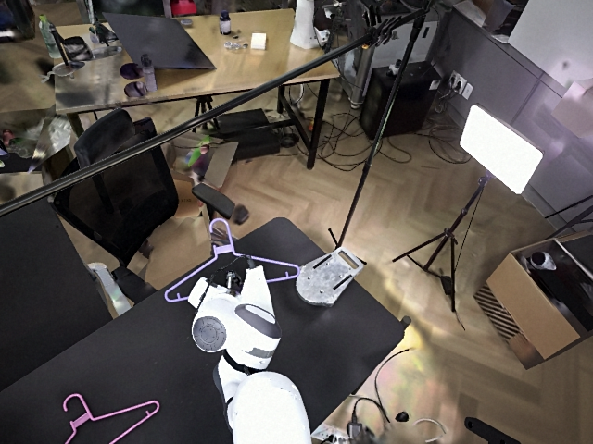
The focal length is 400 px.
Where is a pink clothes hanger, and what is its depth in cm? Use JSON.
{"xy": [72, 424], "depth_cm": 117.3}
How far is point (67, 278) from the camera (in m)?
1.497
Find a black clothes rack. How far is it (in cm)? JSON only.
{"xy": [53, 188], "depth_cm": 75.5}
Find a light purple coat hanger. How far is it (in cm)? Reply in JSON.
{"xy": [225, 250], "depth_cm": 111.3}
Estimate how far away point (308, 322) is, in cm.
144.1
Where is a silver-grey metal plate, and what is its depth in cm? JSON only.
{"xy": [308, 280], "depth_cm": 152.2}
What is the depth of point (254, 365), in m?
0.819
